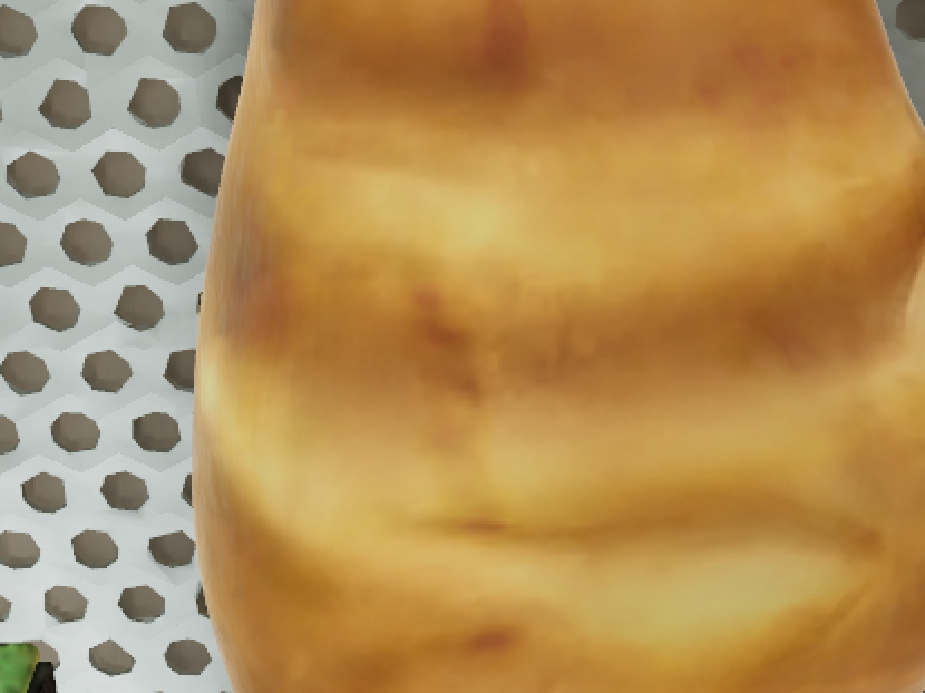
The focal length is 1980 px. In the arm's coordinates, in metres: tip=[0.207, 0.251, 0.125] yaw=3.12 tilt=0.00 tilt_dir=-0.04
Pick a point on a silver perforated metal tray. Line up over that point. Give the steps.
Silver perforated metal tray: at (85, 194)
Spot straight below the gripper: (597, 412)
Offset right in the picture ≈ -0.048 m
Offset up in the picture ≈ 0.023 m
Picture right, in the arm's axes = (cos(yaw), sin(yaw)) = (cos(3.12), sin(3.12)) = (-1.000, 0.022)
Picture up, in the arm's axes = (-sin(yaw), cos(yaw)) = (-0.022, -1.000)
Move = offset right · picture right + offset up · picture up = -0.048 · (-1.000, 0.022) + 0.023 · (-0.022, -1.000) = (0.047, -0.024) m
Goal = tip + move = (0.207, 0.251) + (0.047, -0.024) = (0.254, 0.227) m
Distance to move = √(0.047² + (-0.024)²) = 0.053 m
Lined up before moving (within 0.02 m)? 0.053 ≥ 0.02, so no
